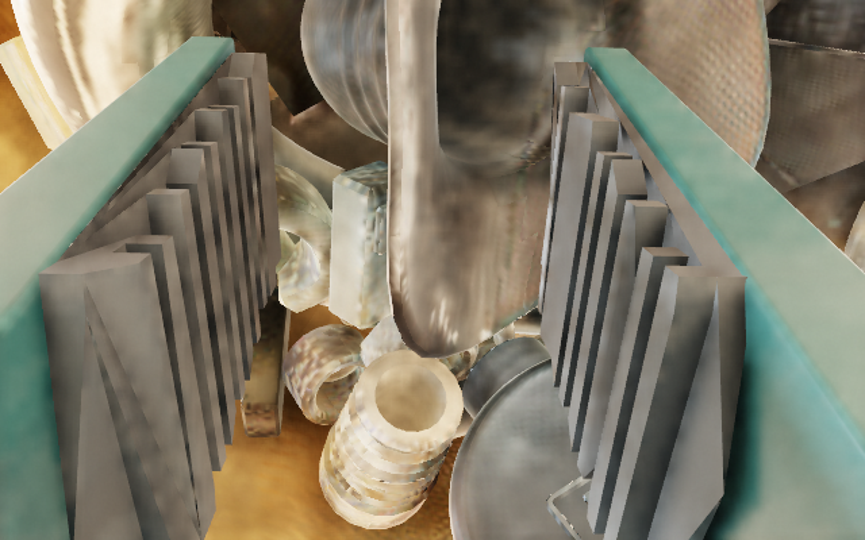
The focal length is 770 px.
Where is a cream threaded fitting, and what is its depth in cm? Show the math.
Pixel: (380, 459)
Edges: (338, 419), (444, 461)
Span in pixels = √((444 - 338)² + (461 - 419)²) = 114 px
Actual span ≈ 2.0 cm
Depth = focal length × actual span / span in pixels = 770 × 2.0 / 114 = 13.5 cm
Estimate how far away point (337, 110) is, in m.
0.133
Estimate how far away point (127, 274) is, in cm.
3.8
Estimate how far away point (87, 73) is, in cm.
11.4
